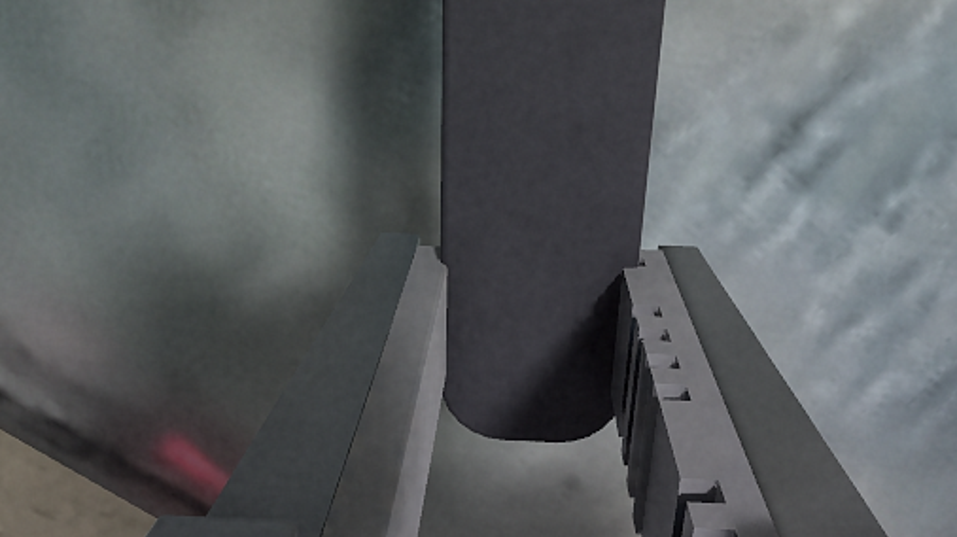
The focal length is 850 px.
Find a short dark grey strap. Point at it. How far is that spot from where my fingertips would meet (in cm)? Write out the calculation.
Where the fingertips would meet: at (535, 302), depth ~ 7.9 cm
Short dark grey strap: at (545, 38), depth ~ 6.5 cm
Ahead = object depth - fingertip depth = 6.5 - 7.9 = -1.4 cm
Right of the fingertips ~ 0.0 cm
Down from the fingertips ~ -2.0 cm
Straight-line distance = sqrt(ahead**2 + right**2 + down**2) = sqrt((-1.4)**2 + 0.0**2 + (-2.0)**2) = 2.4 cm
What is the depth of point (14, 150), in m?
0.140
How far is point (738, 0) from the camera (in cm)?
12.7
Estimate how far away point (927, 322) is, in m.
0.146
